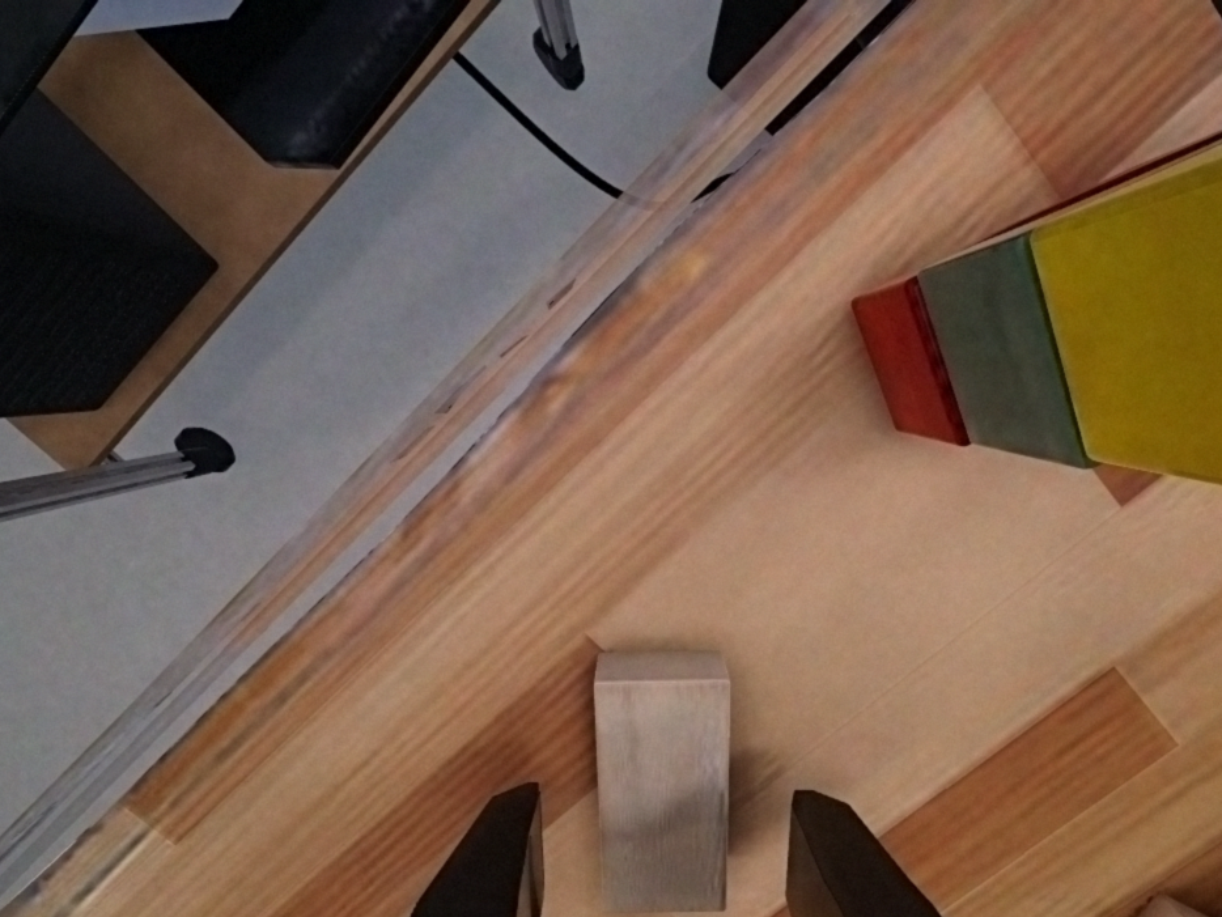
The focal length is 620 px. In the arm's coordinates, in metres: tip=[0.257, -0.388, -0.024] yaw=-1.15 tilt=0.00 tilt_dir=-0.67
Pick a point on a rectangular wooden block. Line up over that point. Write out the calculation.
Rectangular wooden block: at (686, 865)
Spot straight below the gripper: (664, 810)
Error right in the image ≈ 0.006 m
Error up in the image ≈ -0.015 m
Image right, in the arm's axes = (cos(yaw), sin(yaw)) = (cos(-1.15), sin(-1.15)) = (0.408, -0.913)
Image up, in the arm's axes = (-sin(yaw), cos(yaw)) = (0.913, 0.408)
Move = error right × image right + error up × image up = 0.006 × (0.408, -0.913) + (-0.015) × (0.913, 0.408) = (-0.011, -0.012) m
Target = tip + move = (0.257, -0.388) + (-0.011, -0.012) = (0.246, -0.400) m
Distance to move = √((-0.011)² + (-0.012)²) = 0.016 m
Already lined up (within 0.02 m)? 0.016 < 0.02, so yes
